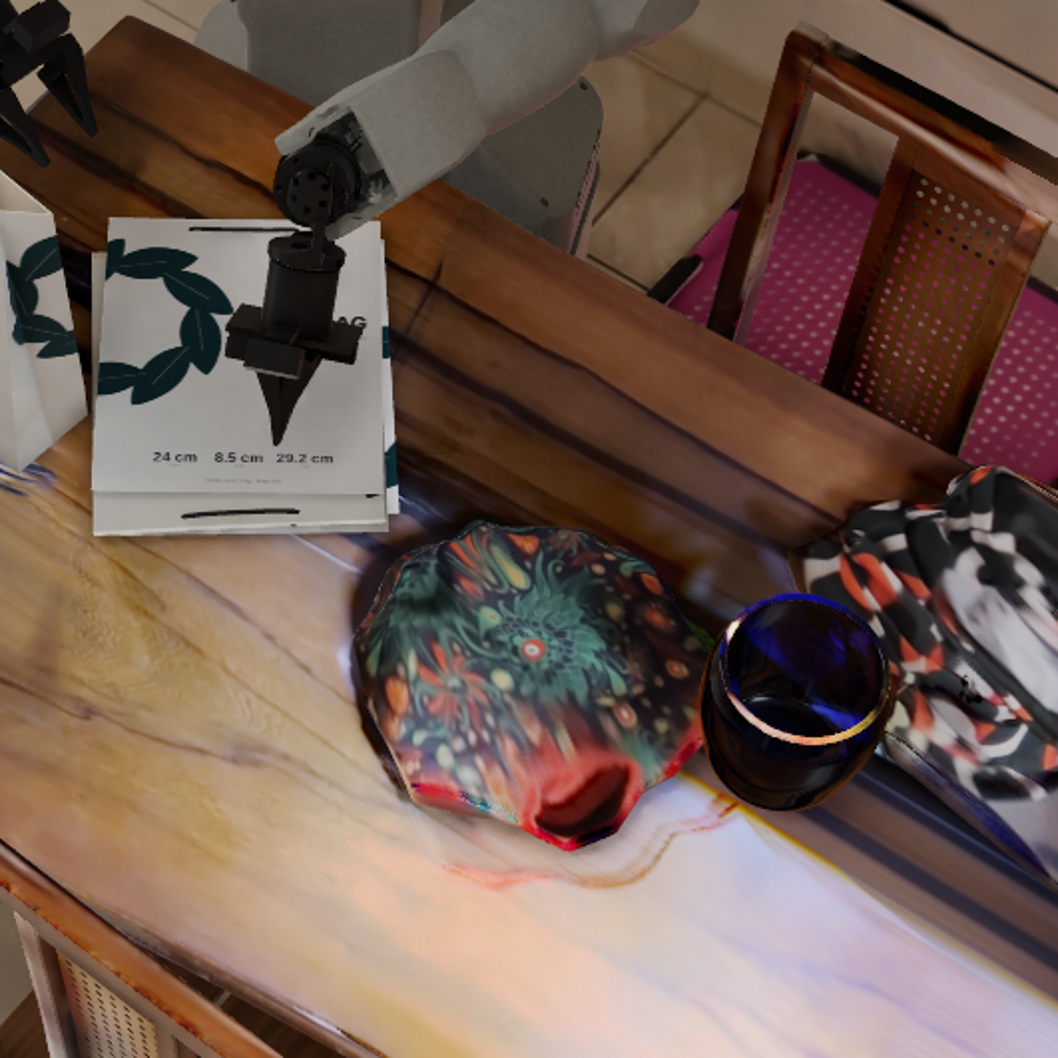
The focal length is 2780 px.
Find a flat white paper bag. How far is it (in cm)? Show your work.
Pixel: (114, 505)
Opposite edges: (93, 513), (384, 513)
Span in pixels = 384 − 93 = 291 px
Physical span ≈ 24.2 cm
Distance from the camera = focal length × physical span ÷ span in pixels = 2780 × 24.2 ÷ 291 = 231.2 cm
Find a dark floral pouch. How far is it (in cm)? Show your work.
Pixel: (519, 660)
Opposite edges: (462, 528), (612, 834)
Span in pixels = √((612 − 462)² + (834 − 528)²) = 341 px
Physical span ≈ 27.5 cm
Distance from the camera = focal length × physical span ÷ span in pixels = 2780 × 27.5 ÷ 341 = 224.2 cm
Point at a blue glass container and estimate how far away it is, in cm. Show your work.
Pixel: (819, 716)
Opposite edges: (795, 594), (795, 810)
Span in pixels = 810 − 594 = 216 px
Physical span ≈ 16.8 cm
Distance from the camera = focal length × physical span ÷ span in pixels = 2780 × 16.8 ÷ 216 = 216.2 cm
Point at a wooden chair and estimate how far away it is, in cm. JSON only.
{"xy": [1027, 188], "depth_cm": 225.1}
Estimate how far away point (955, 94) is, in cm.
342.9
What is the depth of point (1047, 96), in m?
3.336
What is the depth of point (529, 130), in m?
3.132
